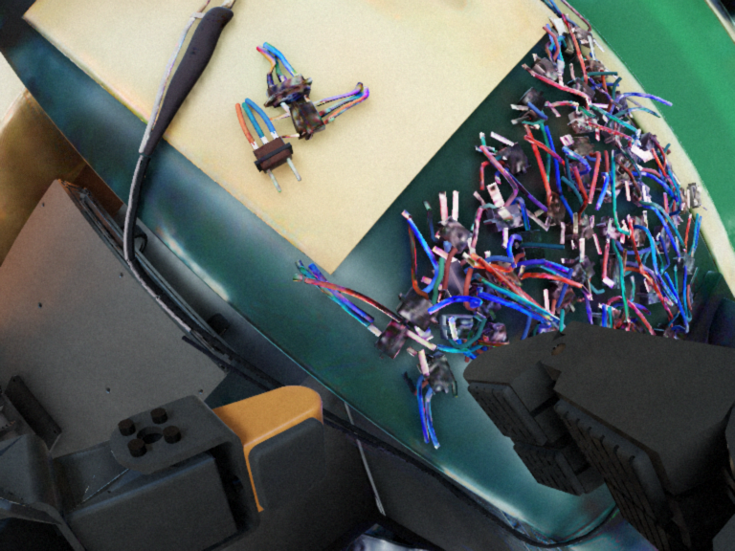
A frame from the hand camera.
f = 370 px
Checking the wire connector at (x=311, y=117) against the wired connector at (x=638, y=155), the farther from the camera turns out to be the wired connector.
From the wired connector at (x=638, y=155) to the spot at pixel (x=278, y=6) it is 12.6 inches.
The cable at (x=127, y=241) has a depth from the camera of 8.3 inches.
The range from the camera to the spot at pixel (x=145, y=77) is 8.2 inches.
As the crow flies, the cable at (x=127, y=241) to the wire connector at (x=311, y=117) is 5.8 inches.
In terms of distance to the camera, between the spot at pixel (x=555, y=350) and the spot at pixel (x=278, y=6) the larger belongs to the spot at pixel (x=278, y=6).
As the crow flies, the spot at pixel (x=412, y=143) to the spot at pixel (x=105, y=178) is 8.7 inches.
